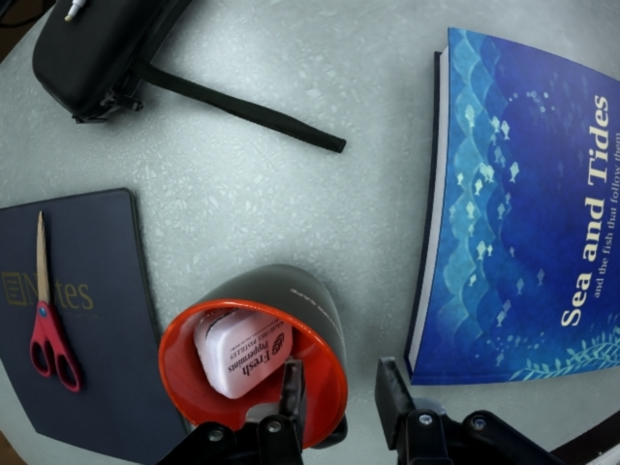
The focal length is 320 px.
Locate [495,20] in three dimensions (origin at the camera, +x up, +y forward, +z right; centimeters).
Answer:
(14.4, 15.6, 12.6)

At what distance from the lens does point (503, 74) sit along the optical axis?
0.441 ft

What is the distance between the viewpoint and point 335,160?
18.7 centimetres

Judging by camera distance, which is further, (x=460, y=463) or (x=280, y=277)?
(x=280, y=277)

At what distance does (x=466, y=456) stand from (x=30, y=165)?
0.376 m

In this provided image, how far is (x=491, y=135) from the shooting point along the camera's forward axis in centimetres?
14.2

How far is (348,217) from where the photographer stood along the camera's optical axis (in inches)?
7.59

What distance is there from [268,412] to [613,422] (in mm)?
1366

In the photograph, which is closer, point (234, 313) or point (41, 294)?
point (234, 313)

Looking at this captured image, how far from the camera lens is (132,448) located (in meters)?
0.246

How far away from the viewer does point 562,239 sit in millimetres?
145

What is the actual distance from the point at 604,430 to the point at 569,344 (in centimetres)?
116.1

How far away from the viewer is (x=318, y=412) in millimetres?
144

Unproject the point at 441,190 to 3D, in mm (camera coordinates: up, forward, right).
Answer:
(24, 167, 74)

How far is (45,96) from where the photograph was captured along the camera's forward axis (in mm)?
202

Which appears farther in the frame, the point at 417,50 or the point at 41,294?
the point at 41,294

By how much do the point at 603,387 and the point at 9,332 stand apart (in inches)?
24.56
